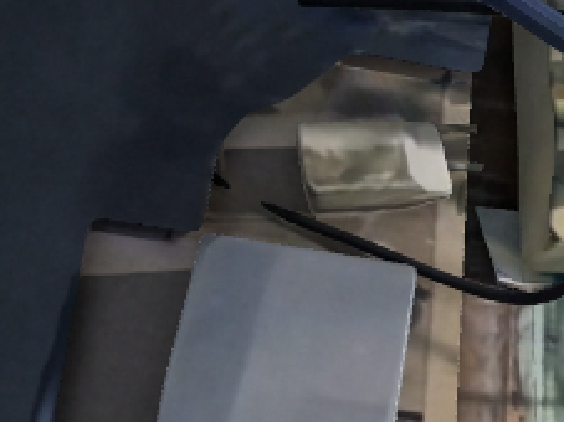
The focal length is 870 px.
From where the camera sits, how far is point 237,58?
393mm

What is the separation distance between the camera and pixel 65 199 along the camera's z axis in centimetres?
36.6

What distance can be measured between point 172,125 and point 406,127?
0.099 metres

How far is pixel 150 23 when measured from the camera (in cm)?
40.0

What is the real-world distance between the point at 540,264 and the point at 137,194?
0.177 meters

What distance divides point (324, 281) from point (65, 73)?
0.157 m

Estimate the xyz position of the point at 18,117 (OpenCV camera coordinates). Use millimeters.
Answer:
(-115, -40, 381)

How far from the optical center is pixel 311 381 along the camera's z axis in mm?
305

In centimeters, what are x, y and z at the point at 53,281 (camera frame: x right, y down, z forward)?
(-9.4, 2.9, 35.2)

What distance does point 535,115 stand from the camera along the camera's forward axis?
399 millimetres

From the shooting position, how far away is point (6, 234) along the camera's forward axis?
359 mm

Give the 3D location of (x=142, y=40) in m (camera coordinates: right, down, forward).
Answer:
(-0.063, -0.075, 0.396)

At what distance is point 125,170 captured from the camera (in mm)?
372

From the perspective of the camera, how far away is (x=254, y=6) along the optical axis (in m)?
0.403

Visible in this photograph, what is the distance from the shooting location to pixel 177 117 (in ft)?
1.253
